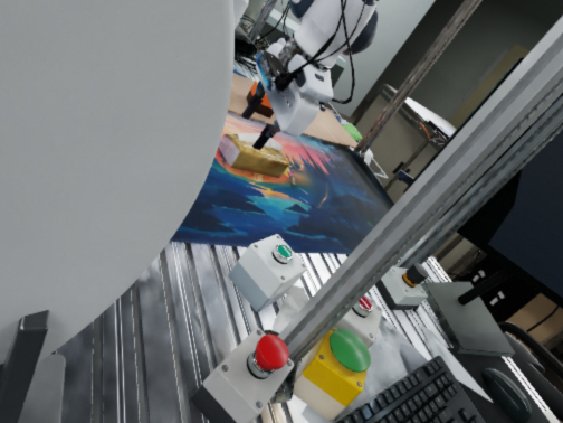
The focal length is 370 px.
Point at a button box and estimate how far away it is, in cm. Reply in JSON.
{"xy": [259, 364], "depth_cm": 37.1}
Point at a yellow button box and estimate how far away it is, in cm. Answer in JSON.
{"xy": [335, 365], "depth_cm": 43.6}
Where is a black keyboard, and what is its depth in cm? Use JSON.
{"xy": [431, 410], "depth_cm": 53.9}
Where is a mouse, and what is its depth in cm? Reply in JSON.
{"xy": [506, 386], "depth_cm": 69.5}
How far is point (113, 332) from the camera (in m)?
0.393
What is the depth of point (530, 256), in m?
0.785
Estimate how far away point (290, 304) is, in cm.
56.9
